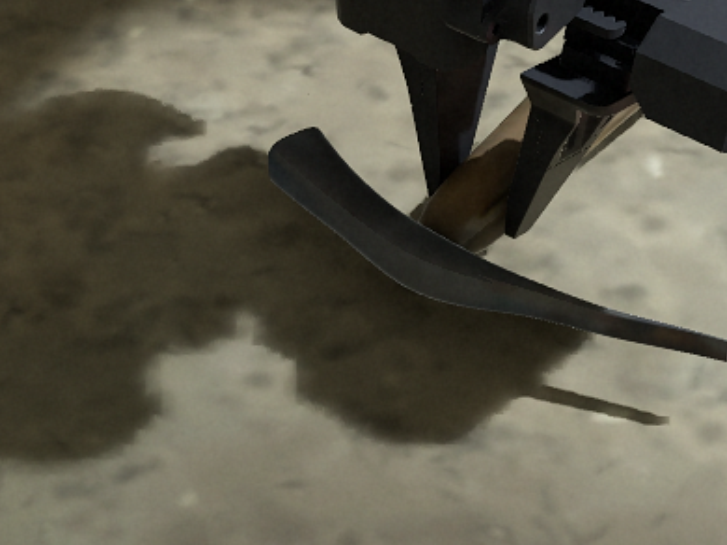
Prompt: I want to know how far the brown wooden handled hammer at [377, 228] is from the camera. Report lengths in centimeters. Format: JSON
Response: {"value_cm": 69.3}

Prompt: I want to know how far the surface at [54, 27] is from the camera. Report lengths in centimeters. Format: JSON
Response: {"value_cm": 82.9}

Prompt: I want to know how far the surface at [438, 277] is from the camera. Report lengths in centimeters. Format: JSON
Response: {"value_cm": 68.3}

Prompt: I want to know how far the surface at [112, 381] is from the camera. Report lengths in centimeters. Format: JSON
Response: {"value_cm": 69.2}

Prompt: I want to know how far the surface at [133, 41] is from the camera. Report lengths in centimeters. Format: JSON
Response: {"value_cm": 82.2}

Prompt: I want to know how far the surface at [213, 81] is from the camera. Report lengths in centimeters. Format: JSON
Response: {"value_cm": 80.4}

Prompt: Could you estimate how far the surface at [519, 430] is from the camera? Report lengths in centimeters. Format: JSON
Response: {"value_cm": 67.5}

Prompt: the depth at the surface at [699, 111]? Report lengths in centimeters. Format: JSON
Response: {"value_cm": 61.5}

